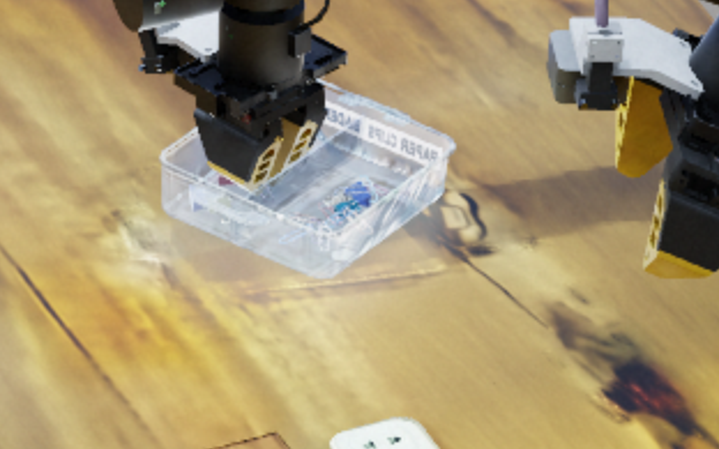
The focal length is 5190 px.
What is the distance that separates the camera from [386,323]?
11.021 ft

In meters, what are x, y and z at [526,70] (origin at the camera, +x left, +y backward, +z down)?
(-0.117, -3.622, -0.108)

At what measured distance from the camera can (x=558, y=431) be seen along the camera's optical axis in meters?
3.265

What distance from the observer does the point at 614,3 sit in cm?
370.0

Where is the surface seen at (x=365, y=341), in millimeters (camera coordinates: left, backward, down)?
(-4, -3341, 76)

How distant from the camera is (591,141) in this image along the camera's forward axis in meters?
3.548

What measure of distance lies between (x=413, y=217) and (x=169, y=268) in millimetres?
174

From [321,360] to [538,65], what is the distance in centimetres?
39.3

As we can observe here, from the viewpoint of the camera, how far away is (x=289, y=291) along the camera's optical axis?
3387 mm

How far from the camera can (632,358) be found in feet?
10.939

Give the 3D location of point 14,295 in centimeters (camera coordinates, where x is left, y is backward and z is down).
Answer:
(22.4, -337.4, 4.6)

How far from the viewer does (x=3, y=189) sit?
3478mm

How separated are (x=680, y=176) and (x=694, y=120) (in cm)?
3.2

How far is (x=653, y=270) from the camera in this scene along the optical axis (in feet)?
9.421

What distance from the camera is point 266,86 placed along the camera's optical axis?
3401 mm
